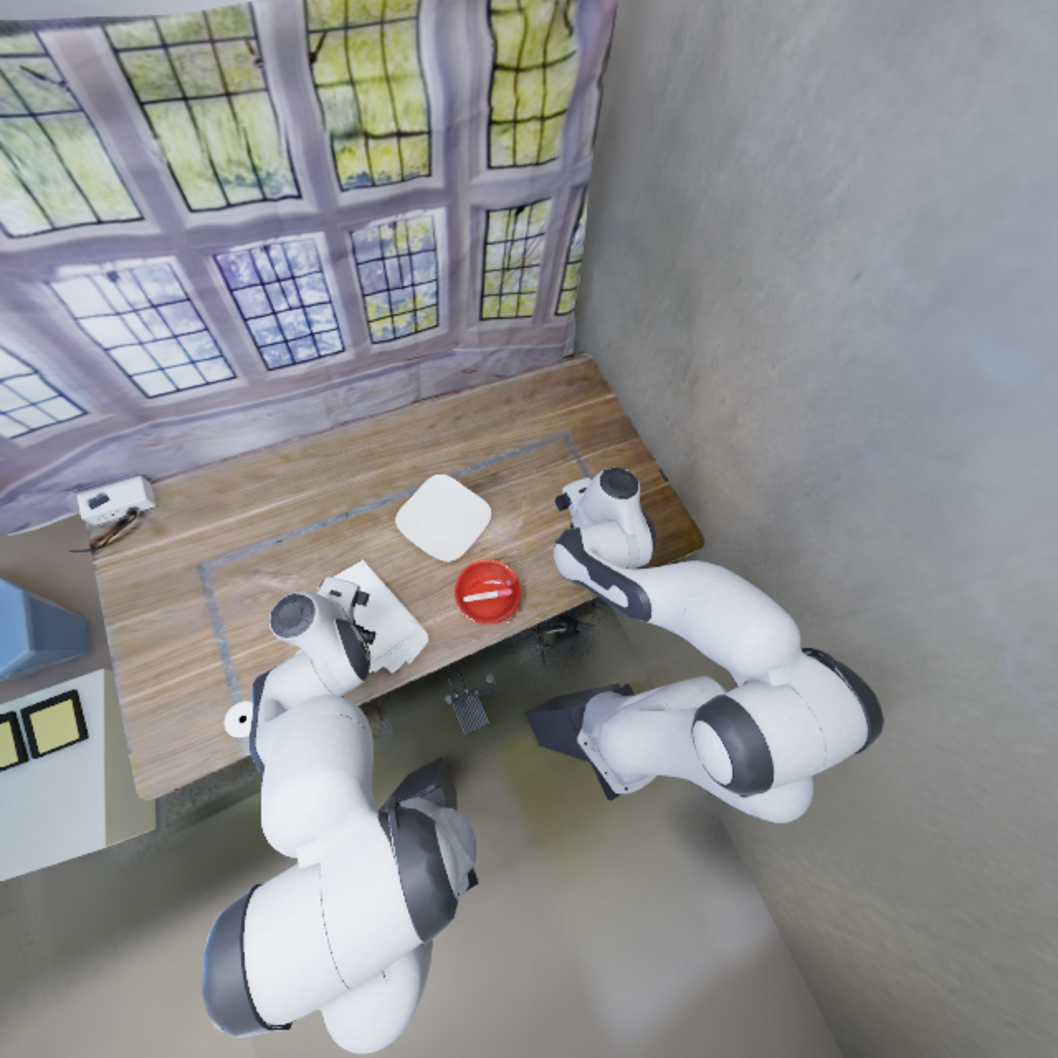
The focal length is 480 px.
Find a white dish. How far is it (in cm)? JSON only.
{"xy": [448, 533], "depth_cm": 129.8}
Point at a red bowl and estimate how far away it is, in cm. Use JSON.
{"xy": [471, 584], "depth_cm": 124.9}
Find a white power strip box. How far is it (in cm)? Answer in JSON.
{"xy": [114, 508], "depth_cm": 115.6}
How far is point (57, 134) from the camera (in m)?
0.639
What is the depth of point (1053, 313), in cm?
60.6
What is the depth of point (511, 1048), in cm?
159.5
